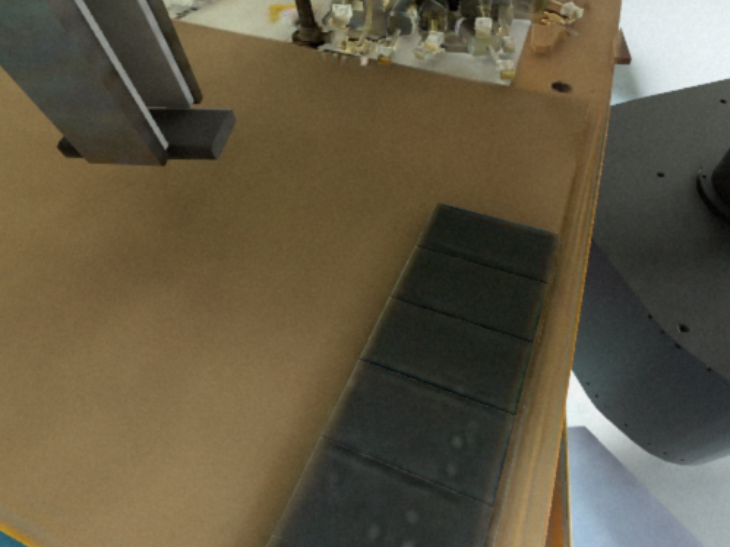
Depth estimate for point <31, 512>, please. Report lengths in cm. 10.3
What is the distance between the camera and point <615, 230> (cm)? 54.6
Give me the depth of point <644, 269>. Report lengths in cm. 50.4
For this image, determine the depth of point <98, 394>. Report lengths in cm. 11.7
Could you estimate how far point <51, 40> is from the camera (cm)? 8.8
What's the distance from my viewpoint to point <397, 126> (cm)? 16.7
